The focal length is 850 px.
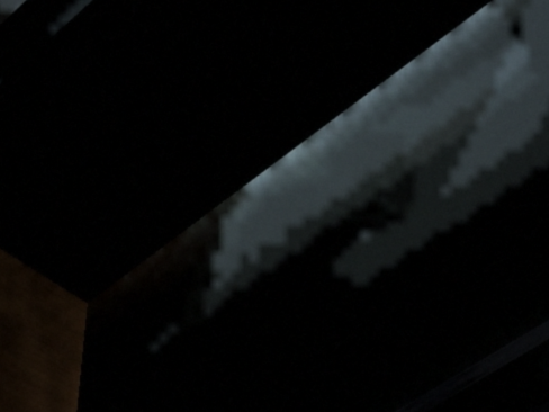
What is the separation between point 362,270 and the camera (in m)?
2.099

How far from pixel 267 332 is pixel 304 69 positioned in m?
0.779

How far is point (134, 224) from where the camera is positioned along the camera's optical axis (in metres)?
2.776

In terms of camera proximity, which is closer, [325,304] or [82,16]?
[325,304]

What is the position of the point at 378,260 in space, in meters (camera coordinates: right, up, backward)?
(0.256, -0.135, -2.080)

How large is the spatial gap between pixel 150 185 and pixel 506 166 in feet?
3.862

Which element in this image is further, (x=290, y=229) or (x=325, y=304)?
(x=290, y=229)

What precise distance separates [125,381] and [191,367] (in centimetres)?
29.0

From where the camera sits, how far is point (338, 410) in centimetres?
188.5

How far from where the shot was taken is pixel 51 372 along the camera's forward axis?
8.637ft

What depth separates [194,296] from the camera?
2.547m

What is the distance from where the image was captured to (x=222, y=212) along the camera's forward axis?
272.0 cm

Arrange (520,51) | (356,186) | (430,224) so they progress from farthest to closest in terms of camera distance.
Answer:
(356,186), (520,51), (430,224)

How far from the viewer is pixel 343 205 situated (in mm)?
2306

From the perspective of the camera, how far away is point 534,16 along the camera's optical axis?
2.215 metres

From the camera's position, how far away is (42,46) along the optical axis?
2.480 metres

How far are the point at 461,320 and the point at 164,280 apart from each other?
1.187 m

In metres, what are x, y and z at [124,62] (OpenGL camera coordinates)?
(-0.418, 0.400, -2.408)

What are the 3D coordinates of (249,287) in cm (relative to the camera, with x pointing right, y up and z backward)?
(-7.0, -22.8, -238.4)

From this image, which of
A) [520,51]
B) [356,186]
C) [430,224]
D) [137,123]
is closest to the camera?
[430,224]

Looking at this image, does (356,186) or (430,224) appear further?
(356,186)

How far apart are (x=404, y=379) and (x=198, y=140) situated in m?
1.099

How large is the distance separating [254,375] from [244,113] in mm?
811
